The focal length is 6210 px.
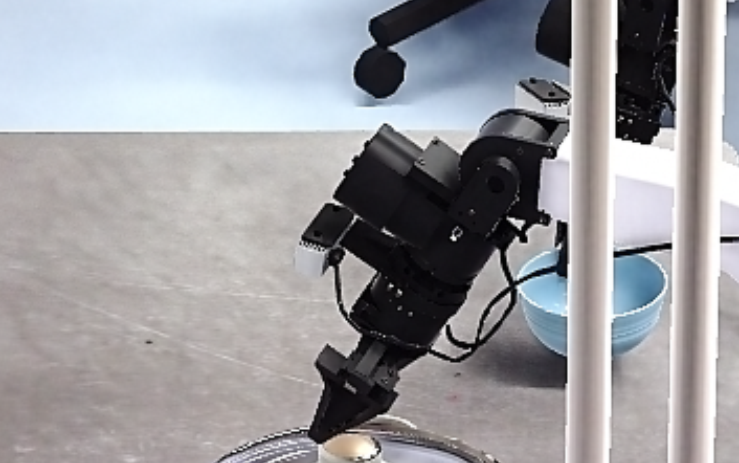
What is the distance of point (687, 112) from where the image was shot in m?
2.915

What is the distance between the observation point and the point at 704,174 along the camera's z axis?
2.929m

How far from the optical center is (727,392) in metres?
4.814

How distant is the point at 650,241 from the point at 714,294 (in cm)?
119.7

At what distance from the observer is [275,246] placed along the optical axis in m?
5.032

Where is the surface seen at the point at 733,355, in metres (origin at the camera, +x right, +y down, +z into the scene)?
(0.286, 0.097, 4.867)

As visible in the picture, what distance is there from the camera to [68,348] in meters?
4.881

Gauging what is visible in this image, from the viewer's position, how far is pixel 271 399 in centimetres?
480.8

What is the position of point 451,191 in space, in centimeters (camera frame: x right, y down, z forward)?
(5.5, -2.7, 419.5)

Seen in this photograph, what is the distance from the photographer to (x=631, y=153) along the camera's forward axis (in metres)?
4.160

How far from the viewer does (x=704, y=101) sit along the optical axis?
2911 millimetres

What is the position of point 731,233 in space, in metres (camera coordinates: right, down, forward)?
(0.242, 0.001, 4.137)

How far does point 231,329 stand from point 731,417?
0.414 meters

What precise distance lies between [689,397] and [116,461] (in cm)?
177.5

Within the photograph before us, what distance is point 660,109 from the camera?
4.834 meters
